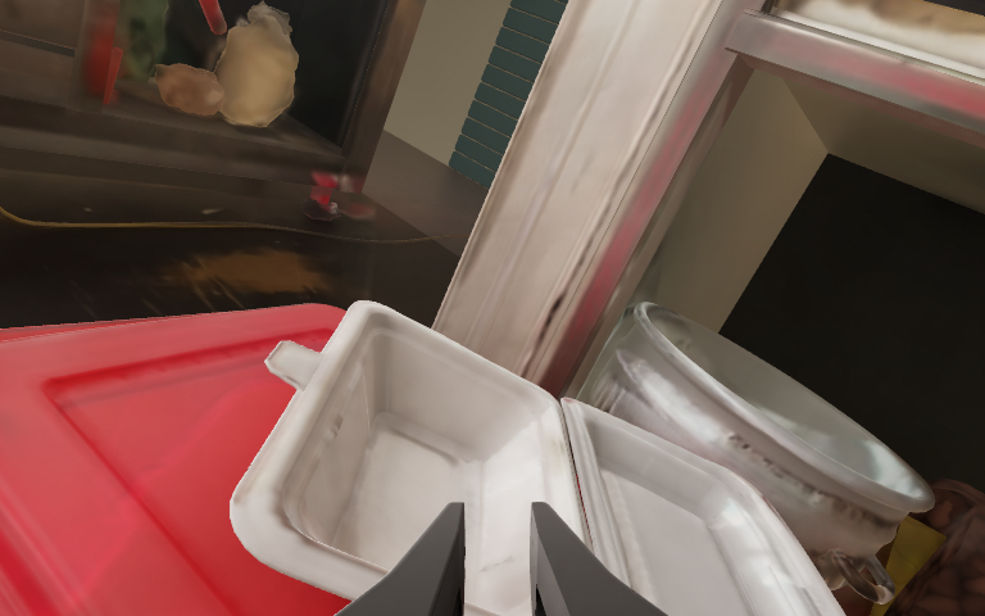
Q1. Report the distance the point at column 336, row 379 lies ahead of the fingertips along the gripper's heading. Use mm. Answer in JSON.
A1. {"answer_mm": 109}

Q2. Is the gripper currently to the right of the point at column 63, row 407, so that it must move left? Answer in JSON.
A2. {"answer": true}

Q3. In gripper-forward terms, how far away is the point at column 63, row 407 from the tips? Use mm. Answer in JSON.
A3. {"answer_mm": 106}

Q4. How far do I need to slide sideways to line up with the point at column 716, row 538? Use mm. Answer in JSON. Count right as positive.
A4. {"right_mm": 117}

